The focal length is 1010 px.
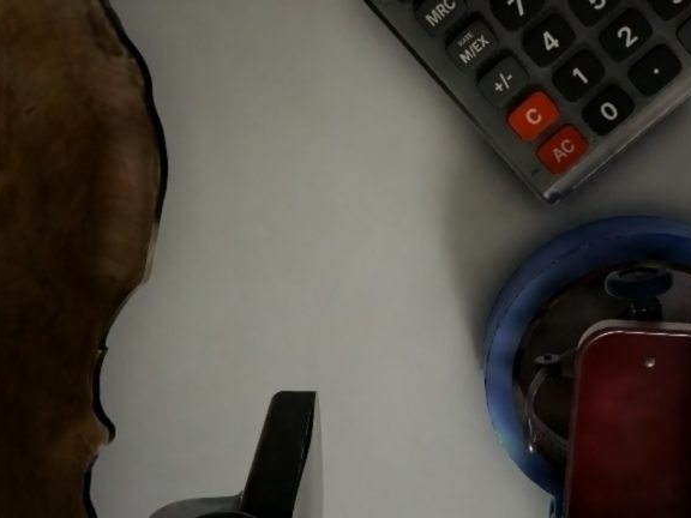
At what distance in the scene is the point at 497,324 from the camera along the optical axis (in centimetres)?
31.5

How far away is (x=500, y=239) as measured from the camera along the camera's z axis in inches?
13.02

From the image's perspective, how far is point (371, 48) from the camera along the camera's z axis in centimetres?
31.9

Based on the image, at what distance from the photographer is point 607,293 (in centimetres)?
33.2

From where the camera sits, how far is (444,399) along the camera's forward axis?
0.348m

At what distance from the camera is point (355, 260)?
338 millimetres

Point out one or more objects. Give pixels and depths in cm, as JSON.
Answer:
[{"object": "red toy wagon", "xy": [665, 380], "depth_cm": 31.0}]

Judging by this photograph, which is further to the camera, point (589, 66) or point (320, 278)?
point (320, 278)

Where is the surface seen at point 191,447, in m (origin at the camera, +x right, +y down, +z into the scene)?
(-0.055, 0.068, 0.363)

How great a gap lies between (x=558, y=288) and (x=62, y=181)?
155 mm

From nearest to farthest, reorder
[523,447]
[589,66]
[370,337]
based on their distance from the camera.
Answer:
[589,66] < [523,447] < [370,337]

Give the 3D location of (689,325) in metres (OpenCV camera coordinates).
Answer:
(0.104, 0.020, 0.301)

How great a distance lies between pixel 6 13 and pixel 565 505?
22.0 cm

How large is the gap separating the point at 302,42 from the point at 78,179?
8.2 centimetres

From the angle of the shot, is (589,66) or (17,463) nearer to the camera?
(589,66)

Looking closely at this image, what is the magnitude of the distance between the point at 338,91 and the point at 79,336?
0.367 feet

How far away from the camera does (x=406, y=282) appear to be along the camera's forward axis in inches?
13.31

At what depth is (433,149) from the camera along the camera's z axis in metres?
0.325
